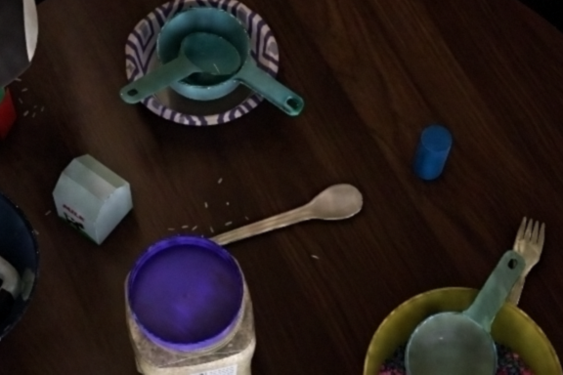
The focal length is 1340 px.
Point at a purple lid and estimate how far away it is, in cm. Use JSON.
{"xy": [194, 271], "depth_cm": 109.0}
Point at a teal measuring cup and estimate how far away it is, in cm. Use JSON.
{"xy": [214, 59], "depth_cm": 134.5}
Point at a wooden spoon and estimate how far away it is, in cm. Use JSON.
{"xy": [318, 208], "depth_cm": 128.3}
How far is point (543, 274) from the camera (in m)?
1.264
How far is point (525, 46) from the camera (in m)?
1.377
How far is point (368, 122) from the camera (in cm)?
133.1
